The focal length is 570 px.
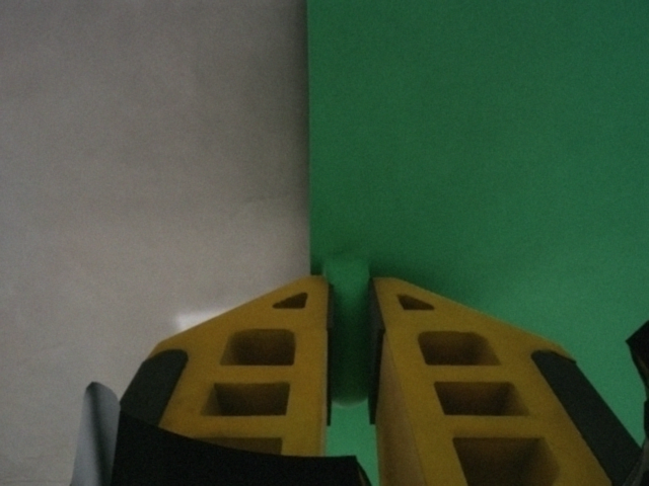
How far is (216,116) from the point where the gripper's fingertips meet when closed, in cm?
4.7

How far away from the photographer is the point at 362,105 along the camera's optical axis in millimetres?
100

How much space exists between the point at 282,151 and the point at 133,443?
111 millimetres

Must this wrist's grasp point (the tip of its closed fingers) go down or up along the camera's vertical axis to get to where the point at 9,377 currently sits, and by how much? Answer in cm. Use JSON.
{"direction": "down", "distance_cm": 2.7}

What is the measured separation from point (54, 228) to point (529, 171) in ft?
0.354

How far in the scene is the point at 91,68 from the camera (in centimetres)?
11.9

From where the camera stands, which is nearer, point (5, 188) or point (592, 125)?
point (592, 125)

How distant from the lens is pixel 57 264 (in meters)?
0.141

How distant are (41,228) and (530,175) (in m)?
0.111

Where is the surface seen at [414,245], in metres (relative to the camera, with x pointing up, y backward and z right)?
(0.000, -0.110, 0.017)

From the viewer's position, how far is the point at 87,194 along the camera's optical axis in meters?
0.132

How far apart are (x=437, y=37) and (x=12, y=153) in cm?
9.6

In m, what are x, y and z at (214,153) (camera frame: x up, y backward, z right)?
(0.020, -0.126, -0.024)

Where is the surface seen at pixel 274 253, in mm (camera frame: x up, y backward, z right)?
(-3, -136, -12)

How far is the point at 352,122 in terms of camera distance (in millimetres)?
101

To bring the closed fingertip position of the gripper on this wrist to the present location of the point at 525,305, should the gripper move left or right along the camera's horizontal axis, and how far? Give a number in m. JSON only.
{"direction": "right", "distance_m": 0.040}

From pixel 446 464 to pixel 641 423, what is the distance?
0.113 m

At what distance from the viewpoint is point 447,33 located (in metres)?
0.099

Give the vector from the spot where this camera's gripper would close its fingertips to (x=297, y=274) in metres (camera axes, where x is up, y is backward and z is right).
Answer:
(0.002, -0.025, -0.011)

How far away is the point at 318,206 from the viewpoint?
104 mm

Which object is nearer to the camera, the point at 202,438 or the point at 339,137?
the point at 202,438

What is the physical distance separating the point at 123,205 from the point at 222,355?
0.065 meters

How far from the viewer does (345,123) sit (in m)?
0.101

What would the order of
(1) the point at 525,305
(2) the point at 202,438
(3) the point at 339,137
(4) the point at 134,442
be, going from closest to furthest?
(4) the point at 134,442 < (2) the point at 202,438 < (3) the point at 339,137 < (1) the point at 525,305

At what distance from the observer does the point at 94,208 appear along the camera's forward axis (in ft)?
0.437

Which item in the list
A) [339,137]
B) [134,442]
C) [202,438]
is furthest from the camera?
[339,137]
